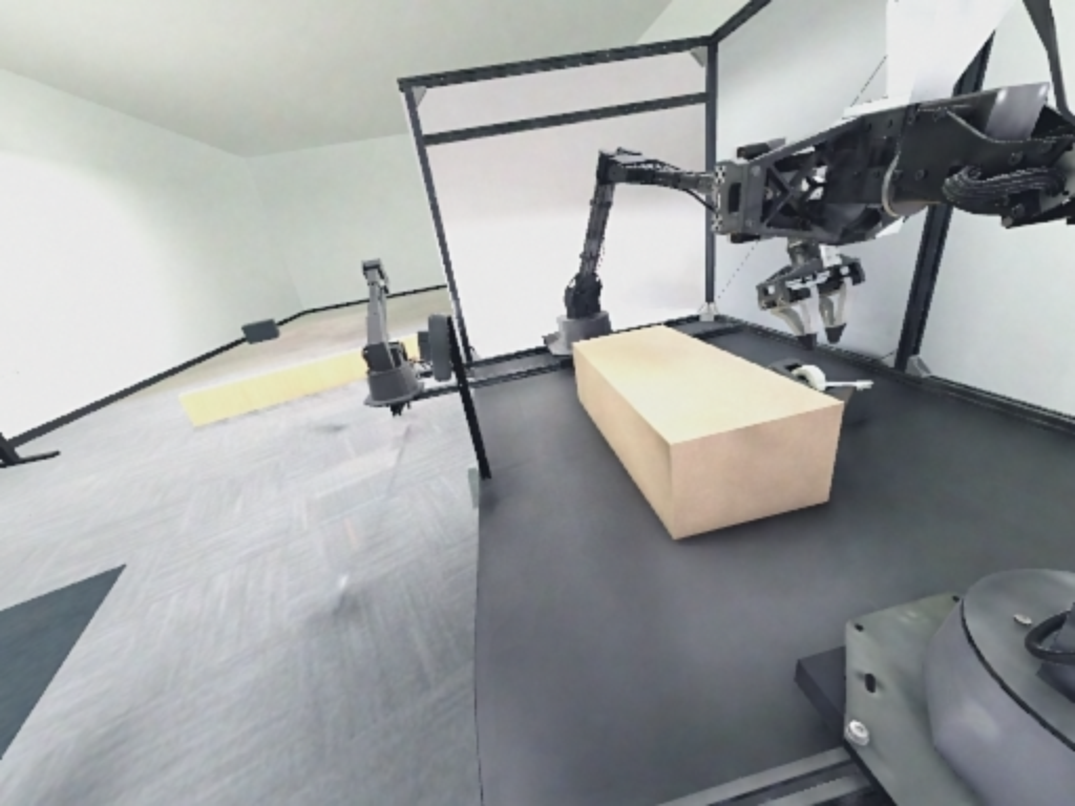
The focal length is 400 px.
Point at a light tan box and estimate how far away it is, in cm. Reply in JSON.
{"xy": [729, 429], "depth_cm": 39.3}
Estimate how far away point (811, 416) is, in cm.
40.1
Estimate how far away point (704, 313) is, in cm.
119.1
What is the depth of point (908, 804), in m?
0.198
